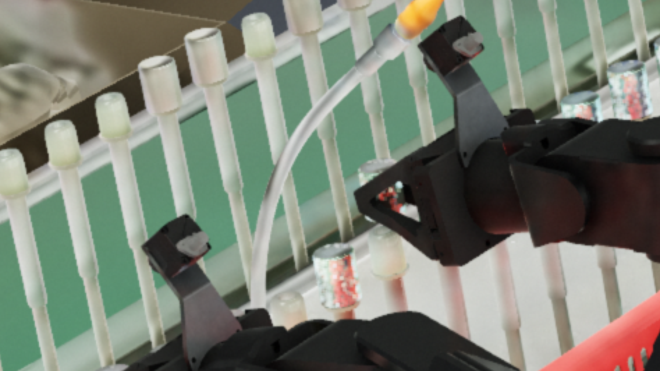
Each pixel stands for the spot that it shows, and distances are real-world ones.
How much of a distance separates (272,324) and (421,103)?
79.5 cm

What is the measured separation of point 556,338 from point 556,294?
185mm

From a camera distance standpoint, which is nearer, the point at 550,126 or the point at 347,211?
the point at 550,126

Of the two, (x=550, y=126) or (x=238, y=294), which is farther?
(x=238, y=294)

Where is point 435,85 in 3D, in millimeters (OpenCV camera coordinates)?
(85, -80, 4303)

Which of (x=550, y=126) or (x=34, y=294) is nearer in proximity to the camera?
(x=550, y=126)

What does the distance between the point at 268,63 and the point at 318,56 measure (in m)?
0.053

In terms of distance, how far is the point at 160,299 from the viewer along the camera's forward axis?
378.2 cm

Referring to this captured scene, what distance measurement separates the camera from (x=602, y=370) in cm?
327.1

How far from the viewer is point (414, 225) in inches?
127.04

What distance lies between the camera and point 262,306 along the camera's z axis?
3470mm

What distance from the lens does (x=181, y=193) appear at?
365.9cm

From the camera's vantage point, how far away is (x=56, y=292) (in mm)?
4019

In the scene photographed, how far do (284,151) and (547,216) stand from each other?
32.8 cm

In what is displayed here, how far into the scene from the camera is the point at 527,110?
126.91 inches

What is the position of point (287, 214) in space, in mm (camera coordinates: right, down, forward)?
(-30, 20, 3753)

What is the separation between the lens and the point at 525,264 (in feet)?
12.230
